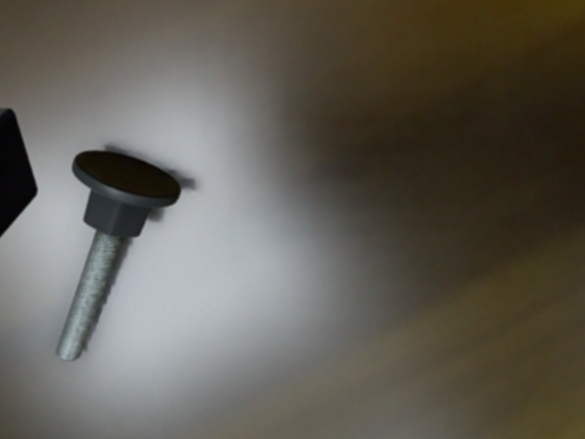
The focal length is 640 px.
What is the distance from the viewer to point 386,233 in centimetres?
27.0

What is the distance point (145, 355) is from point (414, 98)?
15.5 centimetres

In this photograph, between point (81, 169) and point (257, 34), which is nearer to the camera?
point (81, 169)

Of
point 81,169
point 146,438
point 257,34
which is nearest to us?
point 81,169

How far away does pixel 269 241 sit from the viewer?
0.889 feet

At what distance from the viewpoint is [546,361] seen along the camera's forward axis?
27.6 cm

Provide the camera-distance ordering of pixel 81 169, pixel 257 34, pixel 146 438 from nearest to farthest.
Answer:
pixel 81 169, pixel 257 34, pixel 146 438

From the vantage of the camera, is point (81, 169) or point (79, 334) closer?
point (81, 169)

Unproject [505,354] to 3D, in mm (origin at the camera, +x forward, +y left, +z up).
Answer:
(276, -93, -59)

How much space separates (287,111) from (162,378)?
0.405 feet

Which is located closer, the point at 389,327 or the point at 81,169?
the point at 81,169

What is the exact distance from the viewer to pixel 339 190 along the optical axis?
0.879ft

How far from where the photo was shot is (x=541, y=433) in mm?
280

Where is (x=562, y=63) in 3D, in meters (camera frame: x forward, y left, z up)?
(0.260, -0.113, 0.066)

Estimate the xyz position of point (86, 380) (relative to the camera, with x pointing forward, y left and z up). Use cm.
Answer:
(27.9, 8.5, -6.7)

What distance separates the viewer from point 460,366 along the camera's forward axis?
0.277m

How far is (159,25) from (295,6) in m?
0.054

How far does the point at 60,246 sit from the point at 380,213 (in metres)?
0.131

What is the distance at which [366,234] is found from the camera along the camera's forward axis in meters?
0.270

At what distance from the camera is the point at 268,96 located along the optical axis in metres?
0.264

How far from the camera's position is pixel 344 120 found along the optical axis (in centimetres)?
26.4

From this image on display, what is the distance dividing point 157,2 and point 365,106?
92 mm

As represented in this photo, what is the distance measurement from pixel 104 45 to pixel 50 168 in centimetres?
5.4
